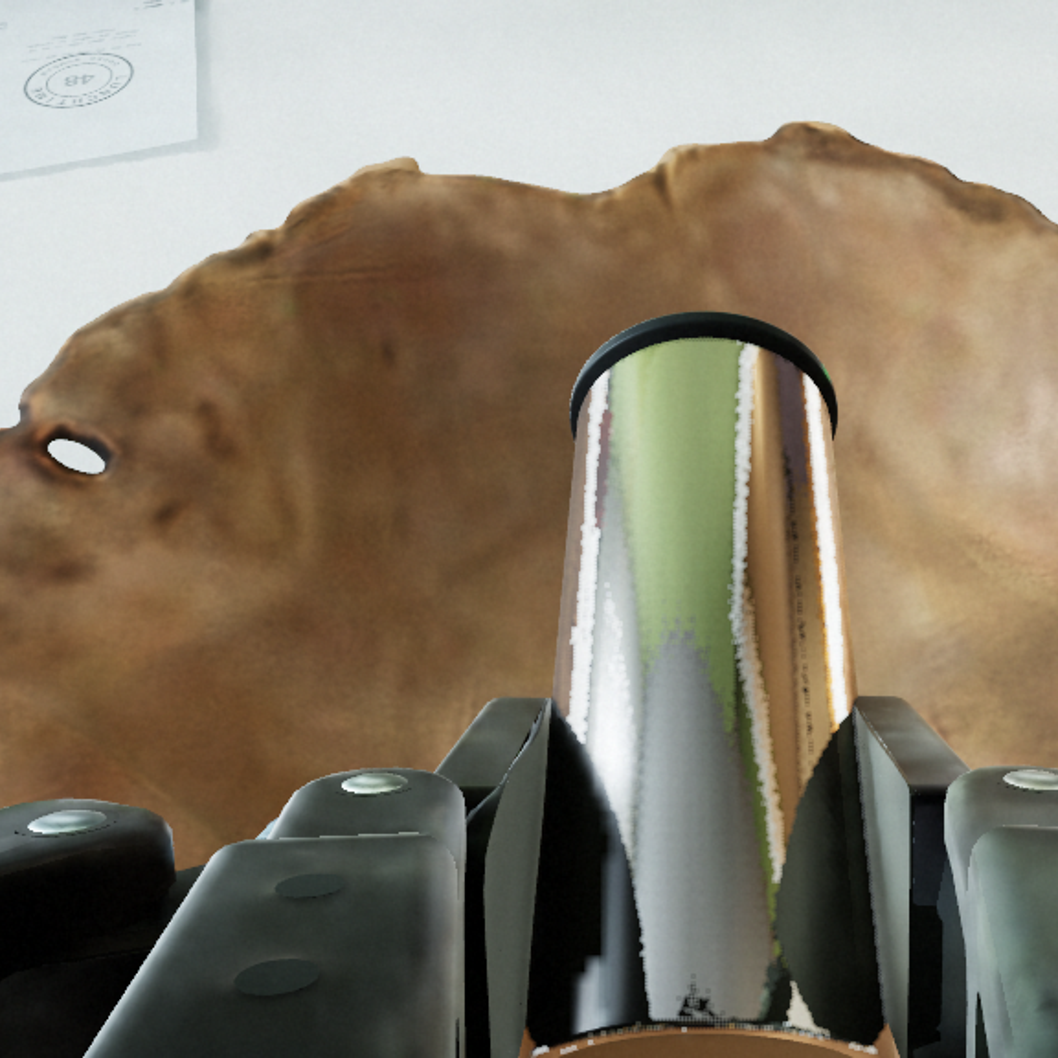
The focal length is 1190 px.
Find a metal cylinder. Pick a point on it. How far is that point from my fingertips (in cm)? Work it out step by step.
Where the fingertips would meet: pixel (703, 794), depth ~ 12.6 cm
Metal cylinder: pixel (652, 733), depth ~ 10.4 cm
Ahead = object depth - fingertip depth = 10.4 - 12.6 = -2.2 cm
Right of the fingertips ~ -0.5 cm
Down from the fingertips ~ -1.0 cm
Total distance = sqrt(ahead**2 + right**2 + down**2) = sqrt((-2.2)**2 + (-0.5)**2 + (-1.0)**2) = 2.5 cm
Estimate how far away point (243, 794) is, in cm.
18.7
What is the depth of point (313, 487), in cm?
22.5
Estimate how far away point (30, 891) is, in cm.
6.7
